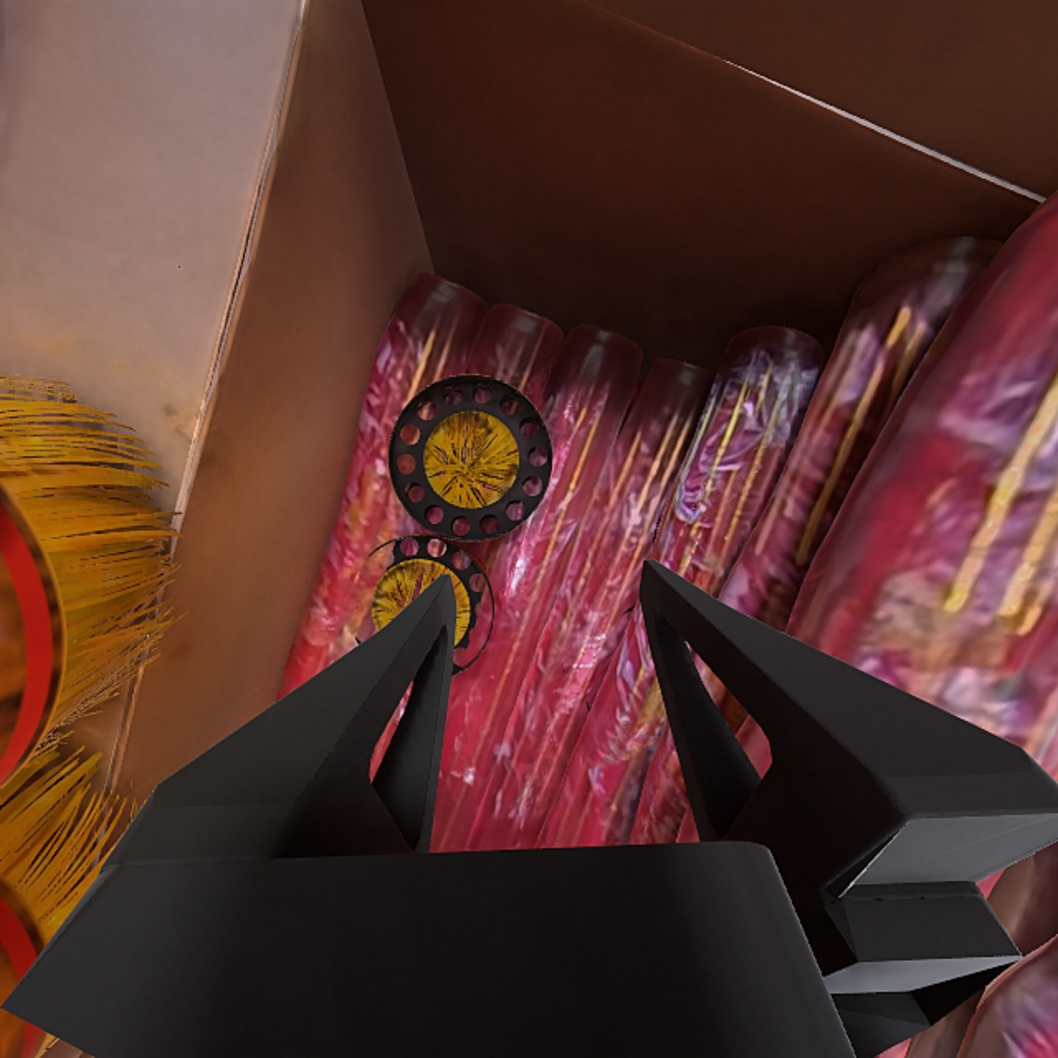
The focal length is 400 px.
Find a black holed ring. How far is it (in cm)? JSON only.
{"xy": [417, 448], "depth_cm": 40.5}
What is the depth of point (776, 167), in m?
0.244
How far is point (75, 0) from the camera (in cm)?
18.3
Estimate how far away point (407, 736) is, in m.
0.095
